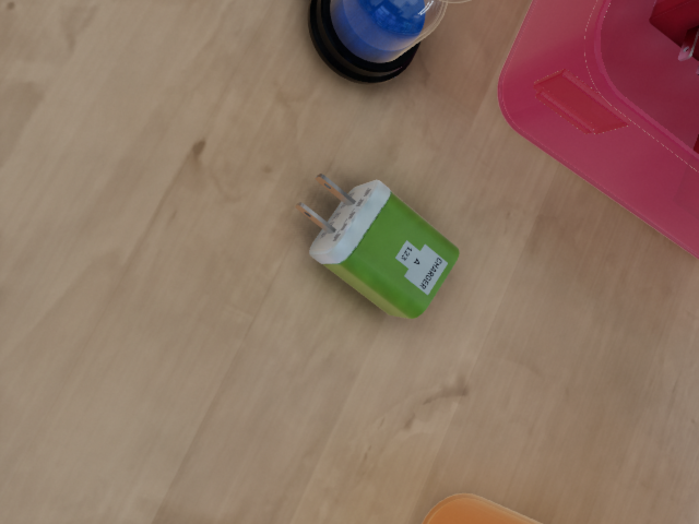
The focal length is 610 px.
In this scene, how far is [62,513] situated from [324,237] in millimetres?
126

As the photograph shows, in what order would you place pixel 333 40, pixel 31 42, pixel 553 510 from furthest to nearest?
pixel 553 510, pixel 333 40, pixel 31 42

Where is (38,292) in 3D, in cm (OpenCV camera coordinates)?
(-10.0, 1.0, 19.8)

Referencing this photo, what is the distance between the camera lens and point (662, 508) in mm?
296

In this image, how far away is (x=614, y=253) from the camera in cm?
28.7

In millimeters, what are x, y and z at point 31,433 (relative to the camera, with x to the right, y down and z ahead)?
(-102, 55, 197)

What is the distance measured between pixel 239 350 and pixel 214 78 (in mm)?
98

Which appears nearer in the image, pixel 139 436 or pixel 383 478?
pixel 139 436

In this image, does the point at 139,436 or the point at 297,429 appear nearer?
the point at 139,436

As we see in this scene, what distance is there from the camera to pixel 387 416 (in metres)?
0.24

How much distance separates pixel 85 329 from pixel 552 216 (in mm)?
196

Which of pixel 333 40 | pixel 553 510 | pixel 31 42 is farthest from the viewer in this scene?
pixel 553 510

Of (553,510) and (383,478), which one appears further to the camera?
(553,510)

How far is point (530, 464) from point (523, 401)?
0.03m

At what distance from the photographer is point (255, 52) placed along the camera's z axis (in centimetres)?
22.5

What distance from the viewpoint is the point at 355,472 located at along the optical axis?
9.36 inches

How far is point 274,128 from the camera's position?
22.7 cm

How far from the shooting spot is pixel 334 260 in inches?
8.24

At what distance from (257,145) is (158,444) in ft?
0.36

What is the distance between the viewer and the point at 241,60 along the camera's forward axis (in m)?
0.22

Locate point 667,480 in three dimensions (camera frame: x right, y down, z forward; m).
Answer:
(0.154, 0.106, 0.297)

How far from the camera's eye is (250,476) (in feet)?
0.73

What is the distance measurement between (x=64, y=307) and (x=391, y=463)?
13.4cm
